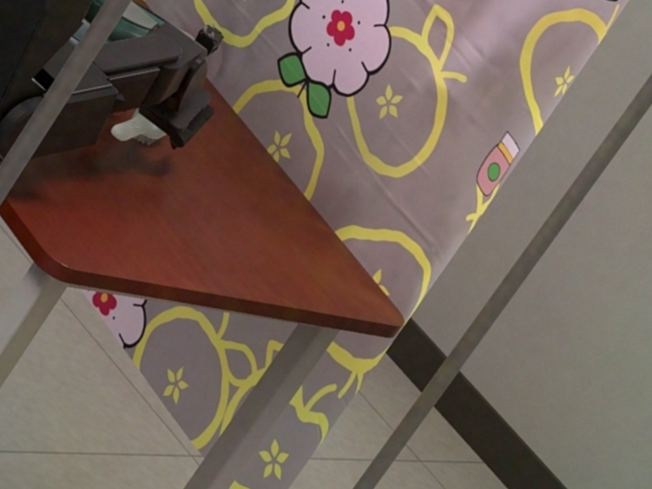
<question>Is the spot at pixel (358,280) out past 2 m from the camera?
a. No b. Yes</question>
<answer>b</answer>
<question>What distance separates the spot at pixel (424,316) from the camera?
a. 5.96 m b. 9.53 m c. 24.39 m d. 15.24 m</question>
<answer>a</answer>
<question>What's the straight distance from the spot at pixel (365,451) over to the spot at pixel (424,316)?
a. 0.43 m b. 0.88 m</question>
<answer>a</answer>
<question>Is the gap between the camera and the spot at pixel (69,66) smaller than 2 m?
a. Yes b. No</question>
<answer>b</answer>
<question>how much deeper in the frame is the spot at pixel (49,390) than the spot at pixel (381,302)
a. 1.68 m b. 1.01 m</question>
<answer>b</answer>
